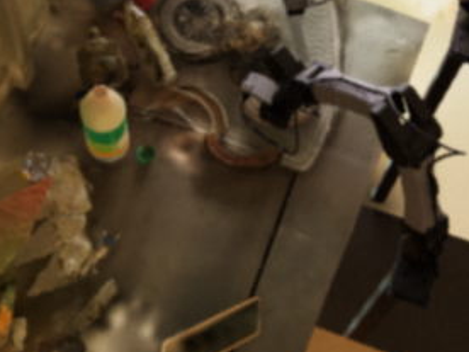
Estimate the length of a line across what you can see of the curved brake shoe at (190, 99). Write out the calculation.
True size: about 16.9 cm
Edge pixels: (168, 85), (227, 124)
Size in pixels = sqrt((227 - 168)^2 + (124 - 85)^2) = 71 px
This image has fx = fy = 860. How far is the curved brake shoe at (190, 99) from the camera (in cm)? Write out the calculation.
Distance = focal length * true size / size in pixels = 860 * 16.9 / 71 = 204.7 cm
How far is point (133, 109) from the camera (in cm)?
203.7
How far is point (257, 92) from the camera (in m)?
1.875
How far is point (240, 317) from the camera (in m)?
1.770
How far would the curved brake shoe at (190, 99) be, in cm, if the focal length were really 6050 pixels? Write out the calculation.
Distance = focal length * true size / size in pixels = 6050 * 16.9 / 71 = 1440.1 cm
